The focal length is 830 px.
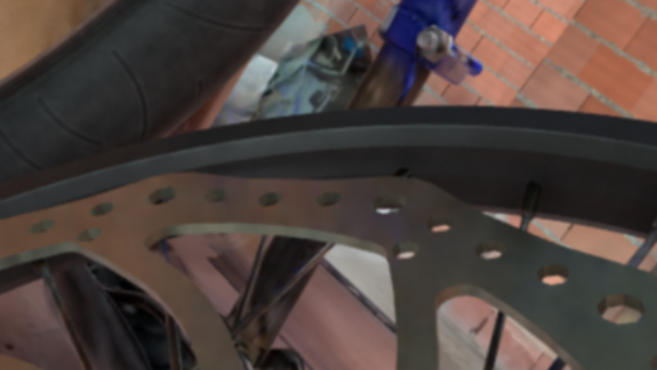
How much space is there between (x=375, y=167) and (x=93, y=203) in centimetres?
8.8

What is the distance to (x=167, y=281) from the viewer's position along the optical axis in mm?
112

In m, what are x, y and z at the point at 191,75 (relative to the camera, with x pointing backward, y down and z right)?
(-0.273, -0.036, -0.044)

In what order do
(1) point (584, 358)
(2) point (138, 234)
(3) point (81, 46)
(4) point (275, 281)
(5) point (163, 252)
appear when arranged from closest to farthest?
(1) point (584, 358)
(2) point (138, 234)
(5) point (163, 252)
(3) point (81, 46)
(4) point (275, 281)

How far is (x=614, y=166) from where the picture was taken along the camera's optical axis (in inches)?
6.98

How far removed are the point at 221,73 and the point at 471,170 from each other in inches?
4.49

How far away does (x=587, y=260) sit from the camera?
0.098m

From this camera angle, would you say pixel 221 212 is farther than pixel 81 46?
No

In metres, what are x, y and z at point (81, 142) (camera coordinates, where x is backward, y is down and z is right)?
(-0.266, -0.013, -0.078)

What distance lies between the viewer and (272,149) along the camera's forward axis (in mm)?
211

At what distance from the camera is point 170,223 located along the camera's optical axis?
125mm

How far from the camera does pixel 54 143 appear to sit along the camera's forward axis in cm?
26.4

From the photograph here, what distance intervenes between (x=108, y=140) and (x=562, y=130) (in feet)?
0.490

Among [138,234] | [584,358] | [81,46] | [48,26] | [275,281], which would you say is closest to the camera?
[584,358]

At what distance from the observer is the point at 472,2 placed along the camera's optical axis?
330 millimetres

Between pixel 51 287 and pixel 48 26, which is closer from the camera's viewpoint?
pixel 51 287

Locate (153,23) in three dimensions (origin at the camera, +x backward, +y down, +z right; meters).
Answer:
(-0.267, -0.052, -0.056)

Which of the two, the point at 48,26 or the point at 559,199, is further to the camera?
the point at 48,26

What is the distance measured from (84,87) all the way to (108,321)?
0.490ft

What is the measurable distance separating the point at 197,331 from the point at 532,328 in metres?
0.040

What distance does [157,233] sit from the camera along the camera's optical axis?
0.124 metres

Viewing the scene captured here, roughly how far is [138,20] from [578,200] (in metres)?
0.153

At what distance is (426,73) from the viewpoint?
33.6 cm
